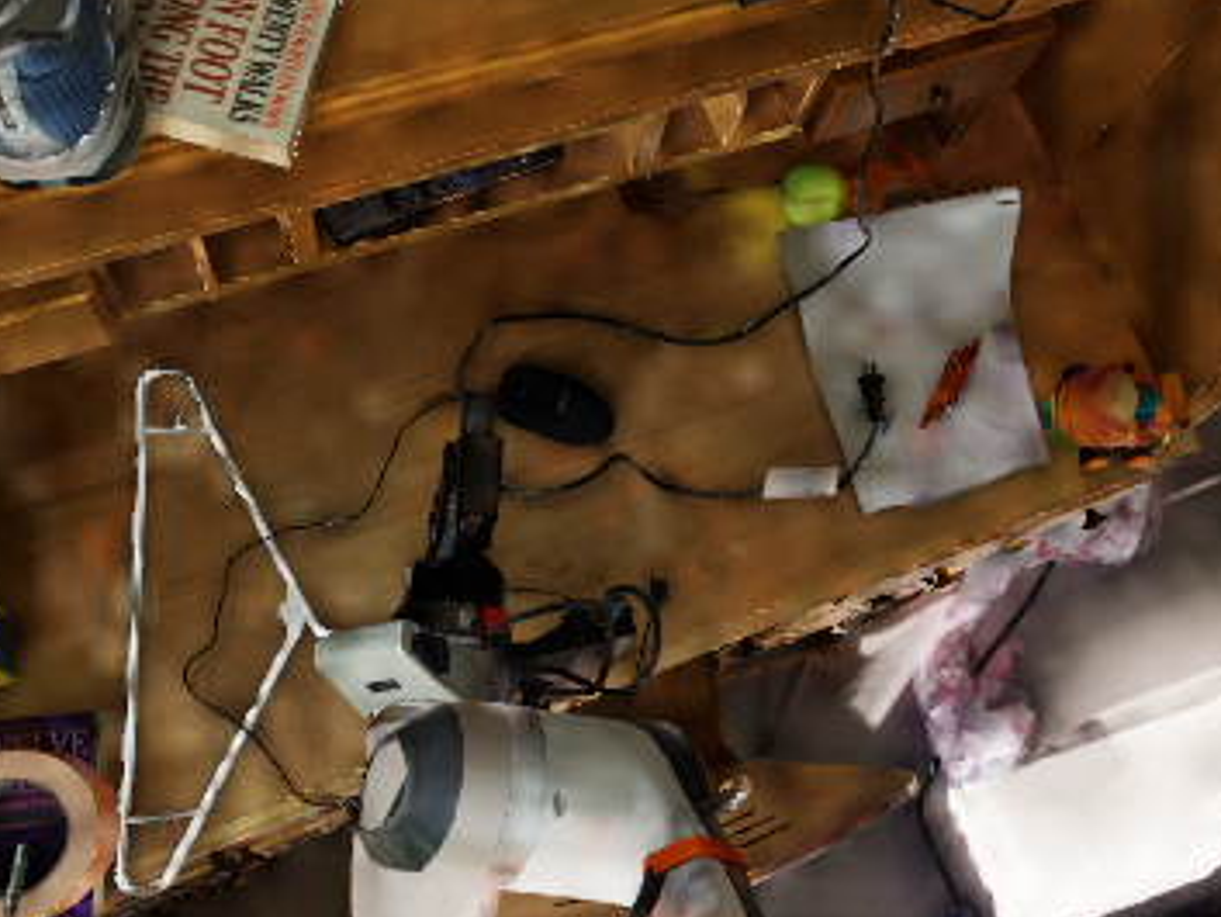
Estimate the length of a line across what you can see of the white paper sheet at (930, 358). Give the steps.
Real size ≈ 27.4 cm
Edge pixels: (901, 211), (958, 494)
Apparent size = √((958 - 901)² + (494 - 211)²) = 289 px
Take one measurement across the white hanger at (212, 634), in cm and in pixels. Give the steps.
Real size ≈ 12.7 cm
Edge pixels: (128, 630), (297, 638)
Apparent size = √((297 - 128)² + (638 - 630)²) = 169 px
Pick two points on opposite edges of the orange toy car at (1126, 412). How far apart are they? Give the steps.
Real size ≈ 12.9 cm
Edge pixels: (1045, 419), (1189, 408)
Apparent size = √((1189 - 1045)² + (419 - 408)²) = 144 px
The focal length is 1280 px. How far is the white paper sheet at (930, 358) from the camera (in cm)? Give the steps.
Depth = focal length × real size / apparent size = 1280 × 27.4 / 289 = 121.4 cm
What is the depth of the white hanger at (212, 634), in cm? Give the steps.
Depth = focal length × real size / apparent size = 1280 × 12.7 / 169 = 96.2 cm
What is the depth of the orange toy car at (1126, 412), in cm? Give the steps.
Depth = focal length × real size / apparent size = 1280 × 12.9 / 144 = 114.7 cm
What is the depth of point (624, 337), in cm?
115.4
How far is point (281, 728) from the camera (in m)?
1.00
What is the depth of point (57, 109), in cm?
58.6
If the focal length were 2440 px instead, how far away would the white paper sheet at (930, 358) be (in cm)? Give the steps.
Depth = focal length × real size / apparent size = 2440 × 27.4 / 289 = 231.3 cm
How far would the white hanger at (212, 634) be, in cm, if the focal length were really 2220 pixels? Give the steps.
Depth = focal length × real size / apparent size = 2220 × 12.7 / 169 = 166.8 cm
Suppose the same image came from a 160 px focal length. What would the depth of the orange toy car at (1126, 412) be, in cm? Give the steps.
Depth = focal length × real size / apparent size = 160 × 12.9 / 144 = 14.3 cm
